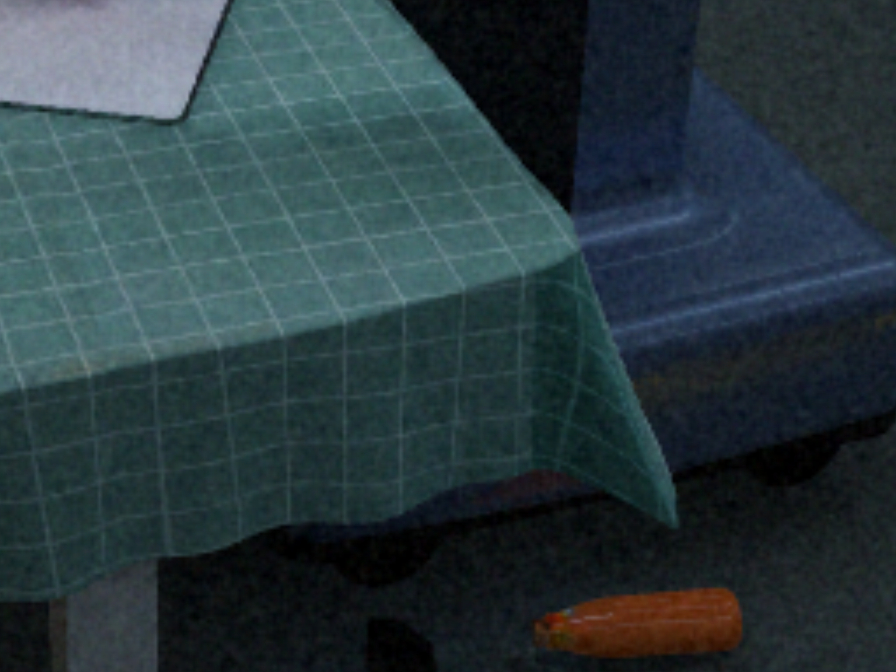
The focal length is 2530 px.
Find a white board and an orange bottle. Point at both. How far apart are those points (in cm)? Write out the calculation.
White board: at (75, 5), depth ≈ 218.8 cm
Orange bottle: at (610, 624), depth ≈ 250.8 cm
Gap across the image ≈ 80.9 cm
Depth gap = 250.8 − 218.8 = 32.0 cm
Straight-line distance = √(gap across the image² + depth gap²) = √(80.9² + 32.0²) = 87.0 cm
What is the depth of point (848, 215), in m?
2.666
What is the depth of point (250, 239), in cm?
188.4
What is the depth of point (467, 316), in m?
1.838
